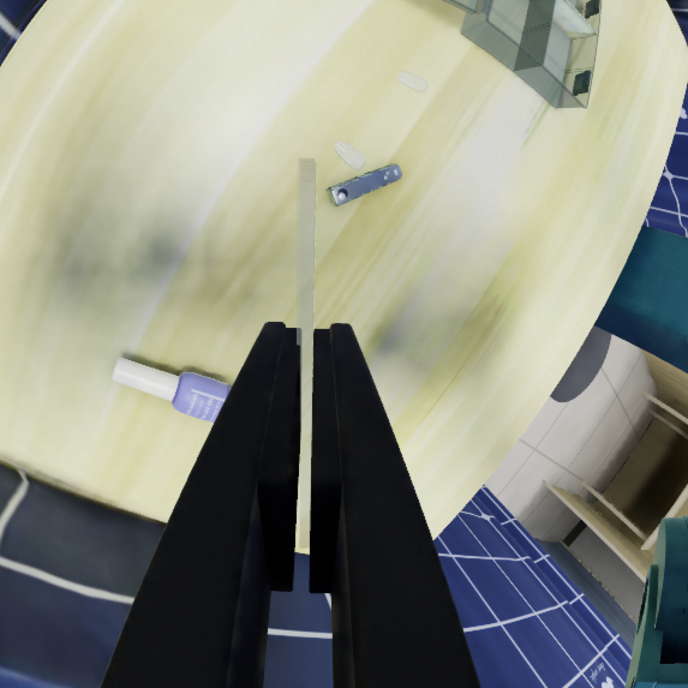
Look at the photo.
how far do I still have to push forward to be even with the transparent grey case near (508,4)
=> Only counting the approach direction, the transparent grey case near (508,4) is forward of the fingertip plane by 0.243 meters.
Robot, how far forward along the approach axis is the nail clipper near (362,189) from your fingertips?
=> The along-axis distance from the fingertips to the nail clipper near (362,189) works out to 0.186 meters.
Do you need to move left to be aligned with the transparent grey case near (508,4)?
=> No.
what correction lines the end effector up with the nail clipper near (362,189)? horizontal and vertical
=> Aiming the tool tip at the nail clipper near (362,189) without moving forward requires 0.031 meters to the right and 0.034 meters up.
